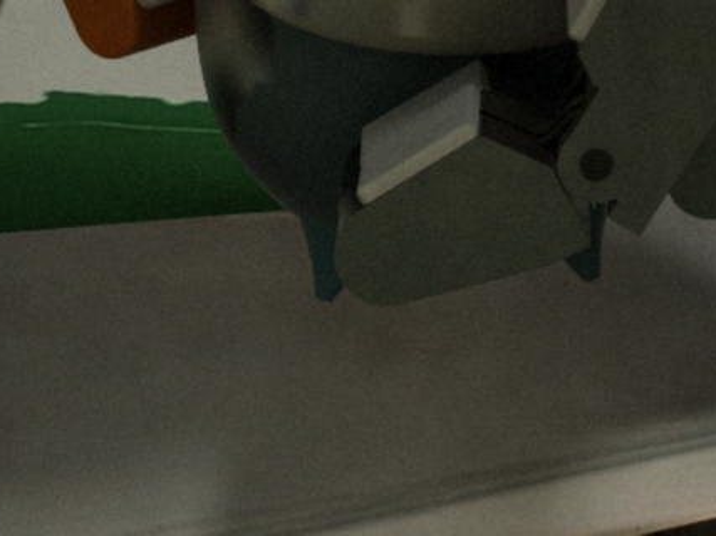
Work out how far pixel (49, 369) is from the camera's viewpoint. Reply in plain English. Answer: The distance from the camera to pixel (49, 369) is 62.6 centimetres.
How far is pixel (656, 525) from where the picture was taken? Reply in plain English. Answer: In this image, the depth of pixel (656, 525) is roughly 57.2 centimetres.
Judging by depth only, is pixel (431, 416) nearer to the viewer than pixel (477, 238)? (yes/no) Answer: No
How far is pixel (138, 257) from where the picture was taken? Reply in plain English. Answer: In this image, the depth of pixel (138, 257) is roughly 66.2 centimetres.
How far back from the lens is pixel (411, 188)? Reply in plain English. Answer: From where the picture was taken, pixel (411, 188) is about 48.2 centimetres away.
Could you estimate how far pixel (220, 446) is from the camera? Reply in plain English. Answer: Seen from the camera, pixel (220, 446) lies at a depth of 60.2 centimetres.
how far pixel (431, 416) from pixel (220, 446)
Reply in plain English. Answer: Between pixel (431, 416) and pixel (220, 446), the distance is 3.9 centimetres.
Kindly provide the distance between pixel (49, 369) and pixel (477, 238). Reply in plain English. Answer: Going straight from pixel (49, 369) to pixel (477, 238) covers 16.3 centimetres.
